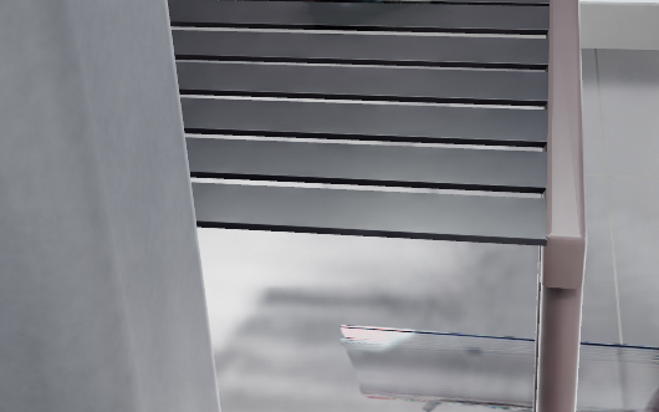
What is the range offset of point [359, 37] behind the stool at [460, 171]?
approx. 14.5 cm
What's the extra depth of point [323, 81] beyond point [262, 219]?
approx. 12.6 cm
How far would I have to move to get from point [323, 81] to point [179, 393] in a straight line?
approx. 32.5 cm
Give me the depth of point [179, 393].
approx. 47.2 cm
What's the camera depth reading for point [435, 5]?
approx. 84.0 cm
Depth to point [137, 366], please.
approx. 41.7 cm
Is point [144, 213] more than 20 cm from where the picture was taken? True or false?
true
